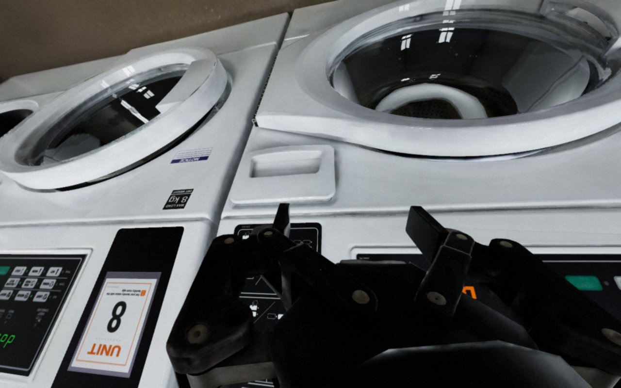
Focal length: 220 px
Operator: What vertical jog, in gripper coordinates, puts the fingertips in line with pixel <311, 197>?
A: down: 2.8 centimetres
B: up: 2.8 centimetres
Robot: A: down: 2.8 centimetres
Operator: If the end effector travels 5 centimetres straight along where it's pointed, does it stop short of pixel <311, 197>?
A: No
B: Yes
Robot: B: Yes
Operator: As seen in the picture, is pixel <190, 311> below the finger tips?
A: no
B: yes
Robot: B: yes
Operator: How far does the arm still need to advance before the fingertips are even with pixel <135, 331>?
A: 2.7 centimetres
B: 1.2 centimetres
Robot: B: 1.2 centimetres
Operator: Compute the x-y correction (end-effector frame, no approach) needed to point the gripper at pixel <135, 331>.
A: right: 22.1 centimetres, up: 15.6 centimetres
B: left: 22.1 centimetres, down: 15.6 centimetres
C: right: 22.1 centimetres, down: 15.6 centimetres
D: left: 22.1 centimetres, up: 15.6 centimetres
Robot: B: left: 22.1 centimetres, down: 15.6 centimetres
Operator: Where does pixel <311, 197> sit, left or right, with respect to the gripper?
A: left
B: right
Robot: A: left
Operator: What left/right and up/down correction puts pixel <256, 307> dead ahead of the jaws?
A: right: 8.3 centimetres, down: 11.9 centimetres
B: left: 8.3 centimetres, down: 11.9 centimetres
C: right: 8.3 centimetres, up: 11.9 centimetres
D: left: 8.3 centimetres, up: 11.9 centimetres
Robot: B: left: 8.3 centimetres, down: 11.9 centimetres
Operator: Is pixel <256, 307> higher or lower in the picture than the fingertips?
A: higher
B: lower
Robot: B: lower
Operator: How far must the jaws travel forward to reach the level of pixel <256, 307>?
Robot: 1.0 centimetres.
